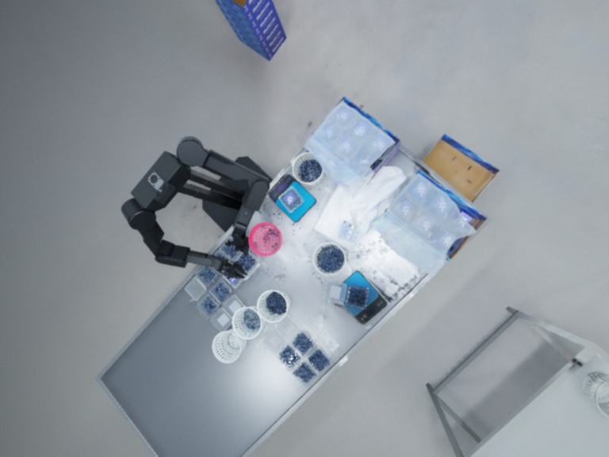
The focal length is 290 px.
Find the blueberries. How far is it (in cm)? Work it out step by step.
Position in the image: (328, 254)
Opposite edges: (317, 259), (343, 259)
Size in the image = 343 − 317 = 26 px
Physical size ≈ 14.7 cm
Distance = focal length × physical size / size in the image = 290 × 14.7 / 26 = 164.0 cm
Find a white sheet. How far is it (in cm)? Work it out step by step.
Position in the image: (369, 204)
Opposite edges: (352, 219), (390, 166)
Size in the image = √((390 − 352)² + (219 − 166)²) = 65 px
Physical size ≈ 35.2 cm
Distance = focal length × physical size / size in the image = 290 × 35.2 / 65 = 157.0 cm
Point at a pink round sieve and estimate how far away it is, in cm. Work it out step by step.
Position in the image: (262, 254)
Opposite edges: (265, 222), (265, 256)
Size in the image = 256 − 222 = 34 px
Physical size ≈ 19.3 cm
Distance = focal length × physical size / size in the image = 290 × 19.3 / 34 = 164.6 cm
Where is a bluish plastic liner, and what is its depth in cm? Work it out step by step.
Position in the image: (358, 133)
Opposite edges: (326, 175), (370, 120)
Size in the image = √((370 − 326)² + (175 − 120)²) = 70 px
Physical size ≈ 36.1 cm
Distance = focal length × physical size / size in the image = 290 × 36.1 / 70 = 149.6 cm
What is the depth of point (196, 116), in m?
2.915
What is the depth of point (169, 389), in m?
1.871
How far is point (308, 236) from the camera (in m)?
1.742
